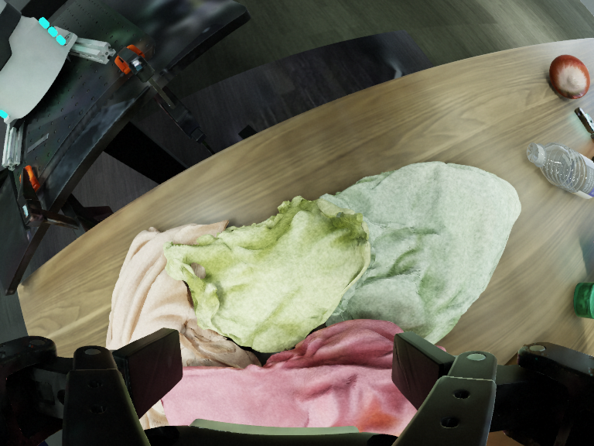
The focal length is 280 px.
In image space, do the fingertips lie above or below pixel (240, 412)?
The fingertips appear above pixel (240, 412) in the camera image.
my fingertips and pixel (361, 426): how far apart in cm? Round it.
Distance is 10 cm.
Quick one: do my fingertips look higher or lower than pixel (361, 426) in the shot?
In the shot, the fingertips appear higher than pixel (361, 426).
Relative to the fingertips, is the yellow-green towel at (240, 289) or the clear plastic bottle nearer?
The yellow-green towel is the nearer one.
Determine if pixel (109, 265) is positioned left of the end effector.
Yes
